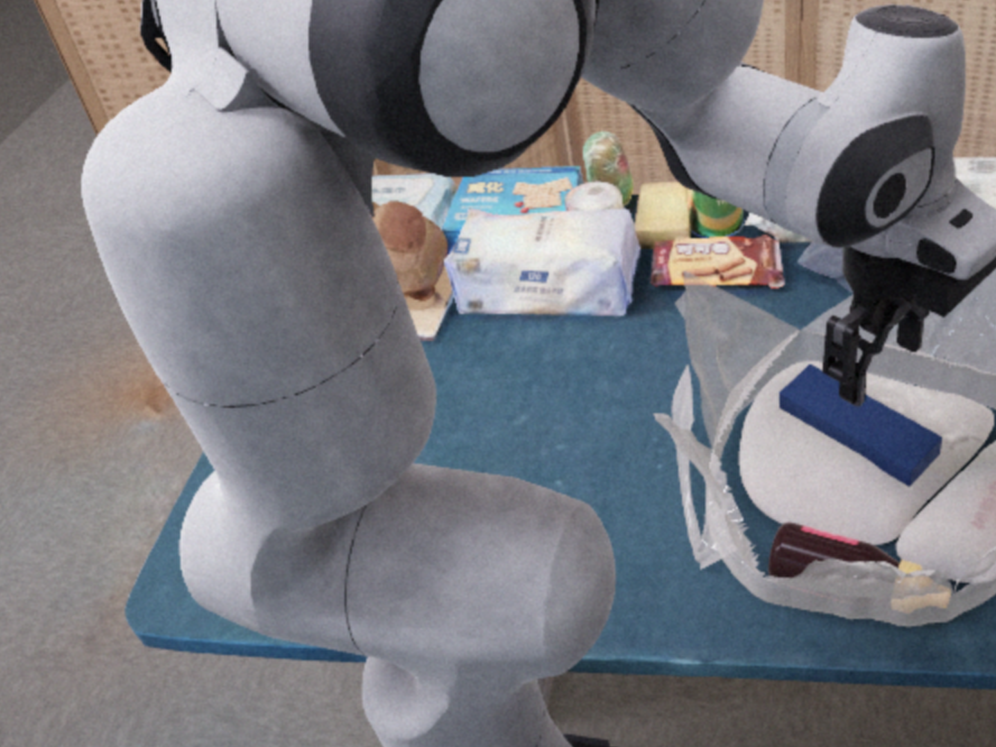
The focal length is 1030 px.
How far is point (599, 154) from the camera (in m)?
1.348
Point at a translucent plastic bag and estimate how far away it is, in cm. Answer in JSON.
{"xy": [722, 322], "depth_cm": 104.2}
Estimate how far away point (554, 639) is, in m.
0.527
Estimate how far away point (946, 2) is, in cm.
183.2
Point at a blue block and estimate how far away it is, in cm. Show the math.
Position in the image: (814, 396)
Opposite edges: (790, 380), (930, 465)
Size in pixels = √((930 - 790)² + (465 - 380)²) = 164 px
Real size ≈ 15.9 cm
Distance = focal length · real size / size in pixels = 1030 · 15.9 / 164 = 99.9 cm
